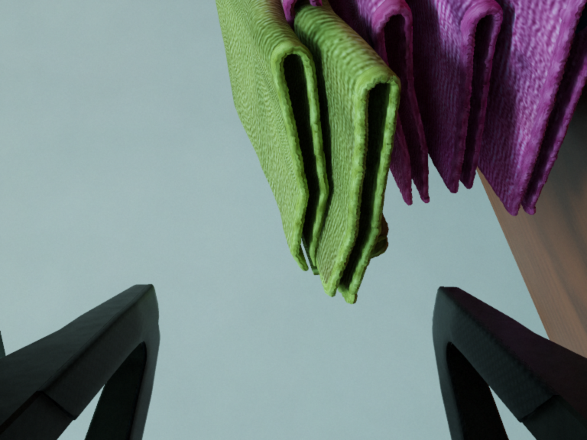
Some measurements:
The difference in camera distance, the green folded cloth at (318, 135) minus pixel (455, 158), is -3 centimeters.
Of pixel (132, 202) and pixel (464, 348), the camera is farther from pixel (132, 202).
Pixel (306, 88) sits 17 centimeters from the camera.
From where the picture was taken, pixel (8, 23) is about 46 centimeters away.
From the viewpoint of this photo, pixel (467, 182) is 23 centimeters away.
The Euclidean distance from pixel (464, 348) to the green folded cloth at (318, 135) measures 8 centimeters.
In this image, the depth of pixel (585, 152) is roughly 22 centimeters.
